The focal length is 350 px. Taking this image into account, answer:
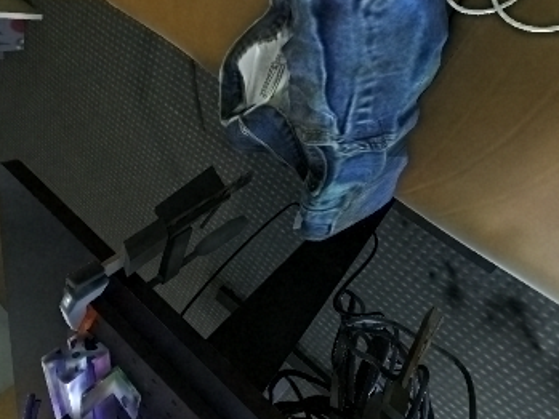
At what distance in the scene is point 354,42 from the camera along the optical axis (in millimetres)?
281

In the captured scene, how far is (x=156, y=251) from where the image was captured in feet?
1.099

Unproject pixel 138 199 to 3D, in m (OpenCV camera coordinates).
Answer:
(-0.611, -0.061, 1.541)

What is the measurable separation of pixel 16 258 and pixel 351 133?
1.365ft

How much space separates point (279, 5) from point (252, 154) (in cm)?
73.9

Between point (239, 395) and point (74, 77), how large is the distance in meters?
1.597

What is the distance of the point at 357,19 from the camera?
273 mm

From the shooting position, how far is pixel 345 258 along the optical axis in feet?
1.854

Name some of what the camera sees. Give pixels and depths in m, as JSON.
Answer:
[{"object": "blue jeans", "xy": [349, 82], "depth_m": 0.290}]

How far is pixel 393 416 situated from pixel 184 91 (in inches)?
43.79

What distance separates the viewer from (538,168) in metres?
0.330

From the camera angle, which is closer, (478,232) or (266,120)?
(266,120)

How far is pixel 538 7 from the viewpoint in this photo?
29.3cm

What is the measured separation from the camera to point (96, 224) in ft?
5.999

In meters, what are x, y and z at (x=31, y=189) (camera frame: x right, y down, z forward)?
(-0.241, -0.023, 0.347)

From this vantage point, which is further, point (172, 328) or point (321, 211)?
point (321, 211)

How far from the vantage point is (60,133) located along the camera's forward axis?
168.1 centimetres

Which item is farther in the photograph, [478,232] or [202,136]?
[202,136]
